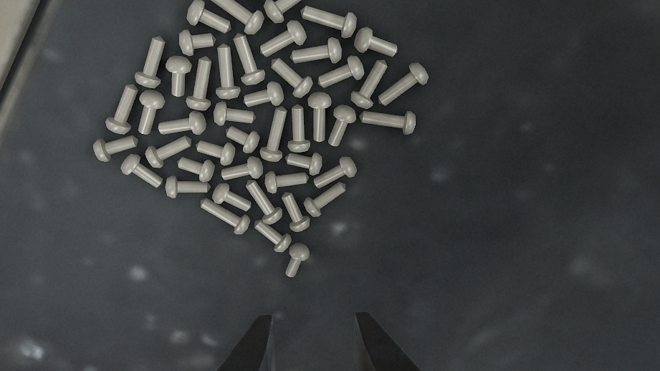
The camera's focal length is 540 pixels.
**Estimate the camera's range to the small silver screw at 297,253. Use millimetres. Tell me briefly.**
Somewhere near 119 mm.

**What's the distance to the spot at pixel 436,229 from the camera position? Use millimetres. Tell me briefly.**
Around 123 mm.

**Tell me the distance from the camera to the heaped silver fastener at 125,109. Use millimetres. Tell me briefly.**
Around 103 mm.

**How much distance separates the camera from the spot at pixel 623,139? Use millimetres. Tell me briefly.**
It's about 116 mm away.

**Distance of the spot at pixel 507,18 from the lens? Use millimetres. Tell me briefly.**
Roughly 103 mm from the viewpoint.

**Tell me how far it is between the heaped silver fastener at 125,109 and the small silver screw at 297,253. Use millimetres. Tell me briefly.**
They're about 46 mm apart.

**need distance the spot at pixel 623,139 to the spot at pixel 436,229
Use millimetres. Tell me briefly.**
Just about 44 mm.

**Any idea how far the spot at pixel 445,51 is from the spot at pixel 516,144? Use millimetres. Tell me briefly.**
26 mm or so.

